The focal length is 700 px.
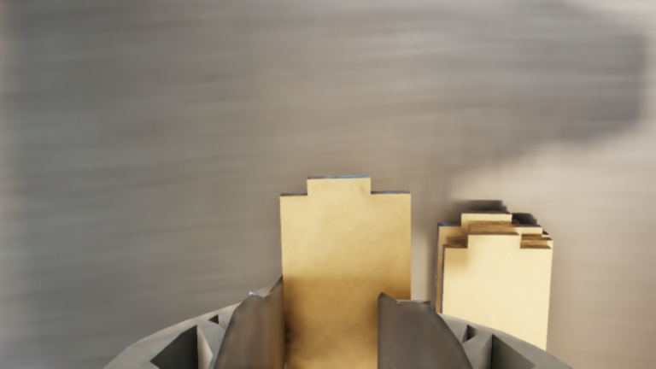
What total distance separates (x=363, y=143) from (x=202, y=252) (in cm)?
4.3

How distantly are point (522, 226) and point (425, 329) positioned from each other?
6.2 centimetres

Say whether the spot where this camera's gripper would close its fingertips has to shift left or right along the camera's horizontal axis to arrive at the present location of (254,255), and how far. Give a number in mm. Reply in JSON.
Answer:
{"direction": "left", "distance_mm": 20}

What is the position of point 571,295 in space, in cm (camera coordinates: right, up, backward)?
(5.4, -2.5, -15.5)

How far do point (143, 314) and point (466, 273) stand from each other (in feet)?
0.235

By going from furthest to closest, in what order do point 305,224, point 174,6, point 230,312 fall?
point 174,6, point 305,224, point 230,312

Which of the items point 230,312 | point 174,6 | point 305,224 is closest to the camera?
point 230,312

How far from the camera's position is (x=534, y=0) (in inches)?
5.66

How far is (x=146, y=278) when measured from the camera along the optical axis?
15.5 centimetres

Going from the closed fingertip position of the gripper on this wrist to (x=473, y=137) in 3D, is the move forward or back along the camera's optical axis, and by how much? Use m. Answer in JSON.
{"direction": "forward", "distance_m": 0.024}

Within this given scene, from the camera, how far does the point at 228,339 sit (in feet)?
0.237

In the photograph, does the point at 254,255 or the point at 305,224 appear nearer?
the point at 305,224

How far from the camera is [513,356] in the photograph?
88 mm

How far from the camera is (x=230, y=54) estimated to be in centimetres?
14.6

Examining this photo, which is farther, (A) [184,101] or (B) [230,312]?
(A) [184,101]

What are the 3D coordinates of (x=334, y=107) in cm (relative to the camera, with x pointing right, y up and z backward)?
(0.1, 1.6, -14.8)

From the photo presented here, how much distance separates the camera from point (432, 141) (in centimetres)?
14.9

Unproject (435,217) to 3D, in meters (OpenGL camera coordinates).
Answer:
(0.023, -0.007, -0.152)

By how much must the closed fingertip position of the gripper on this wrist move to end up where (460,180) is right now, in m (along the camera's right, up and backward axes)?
(0.025, 0.025, -0.026)

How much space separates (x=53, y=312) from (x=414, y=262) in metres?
0.081

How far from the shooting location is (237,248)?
153 mm

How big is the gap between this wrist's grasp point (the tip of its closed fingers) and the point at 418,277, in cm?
3.4

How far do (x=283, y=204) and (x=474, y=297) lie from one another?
50 millimetres

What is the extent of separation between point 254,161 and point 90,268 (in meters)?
0.044

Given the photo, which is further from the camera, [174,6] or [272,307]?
[174,6]

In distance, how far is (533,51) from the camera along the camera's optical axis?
0.146m

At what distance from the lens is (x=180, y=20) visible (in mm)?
145
